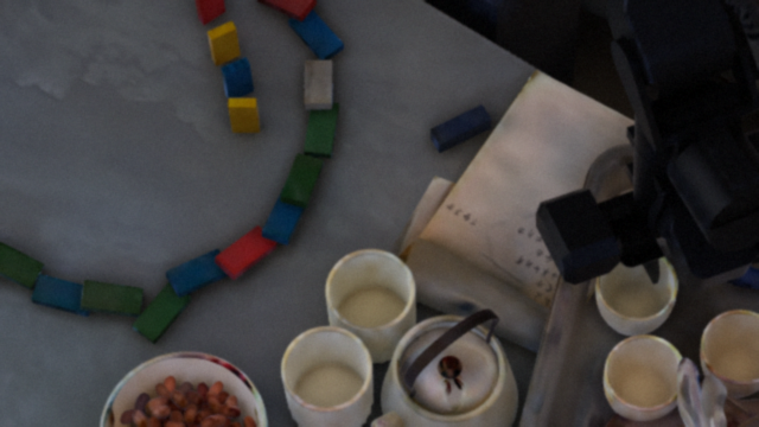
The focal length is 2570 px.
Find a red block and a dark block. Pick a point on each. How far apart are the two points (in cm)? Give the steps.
Red block: pixel (250, 247), depth ≈ 190.2 cm
Dark block: pixel (441, 138), depth ≈ 193.0 cm
Difference in the image plane ≈ 16.4 cm
Depth difference = 193.0 - 190.2 = 2.8 cm
Straight-line distance = sqrt(difference in the image plane^2 + depth difference^2) = sqrt(16.4^2 + 2.8^2) = 16.6 cm
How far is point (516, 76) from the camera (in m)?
1.968
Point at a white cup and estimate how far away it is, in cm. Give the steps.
Position in the image: (318, 381)
Edge pixels: (281, 376), (372, 376)
Apparent span = 372 - 281 = 91 px
Real span ≈ 6.4 cm
Distance from the camera = focal length * real span / apparent span = 2570 * 6.4 / 91 = 180.7 cm
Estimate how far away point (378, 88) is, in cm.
196.7
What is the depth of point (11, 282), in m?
1.908
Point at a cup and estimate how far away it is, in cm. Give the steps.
Position in the image: (632, 369)
Edge pixels: (637, 420), (645, 334)
Apparent span = sqrt((645 - 637)^2 + (420 - 334)^2) = 86 px
Real span ≈ 6.1 cm
Distance from the camera = focal length * real span / apparent span = 2570 * 6.1 / 86 = 182.3 cm
